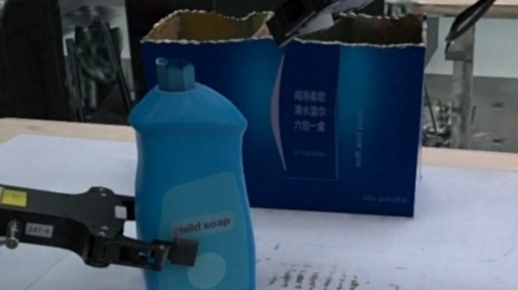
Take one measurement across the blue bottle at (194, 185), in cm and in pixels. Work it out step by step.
Real size: about 8.0 cm
Edge pixels: (134, 190), (244, 182)
Size in the image = sqrt((244 - 134)^2 + (190 - 182)^2) = 110 px
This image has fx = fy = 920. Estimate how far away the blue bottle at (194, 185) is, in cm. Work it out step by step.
Depth = focal length * real size / size in the image = 920 * 8.0 / 110 = 66.9 cm
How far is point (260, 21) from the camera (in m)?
0.898
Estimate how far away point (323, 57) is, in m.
0.800
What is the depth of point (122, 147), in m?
1.045
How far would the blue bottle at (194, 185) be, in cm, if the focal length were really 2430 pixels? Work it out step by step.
Depth = focal length * real size / size in the image = 2430 * 8.0 / 110 = 176.7 cm
